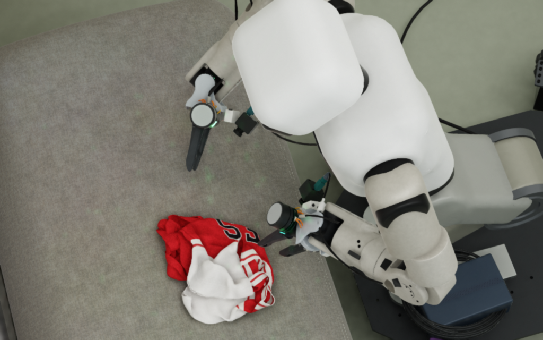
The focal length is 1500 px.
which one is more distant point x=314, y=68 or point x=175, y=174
Point x=175, y=174.
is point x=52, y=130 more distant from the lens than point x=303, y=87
Yes.
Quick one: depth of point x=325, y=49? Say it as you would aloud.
Two hundred five centimetres.
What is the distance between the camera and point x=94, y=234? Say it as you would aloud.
Two hundred sixty-five centimetres.
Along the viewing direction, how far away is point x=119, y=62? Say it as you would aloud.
Two hundred seventy-nine centimetres.
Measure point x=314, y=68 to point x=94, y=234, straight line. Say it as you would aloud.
Seventy-seven centimetres.
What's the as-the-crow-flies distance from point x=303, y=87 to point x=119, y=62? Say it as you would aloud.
Eighty-two centimetres.
